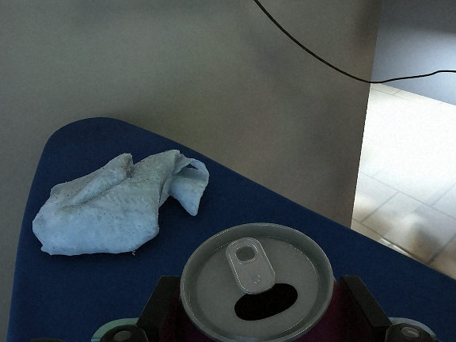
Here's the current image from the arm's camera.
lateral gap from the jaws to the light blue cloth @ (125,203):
left by 0.101 meters
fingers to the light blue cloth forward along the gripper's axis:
0.142 meters
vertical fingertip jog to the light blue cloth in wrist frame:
up by 0.004 meters
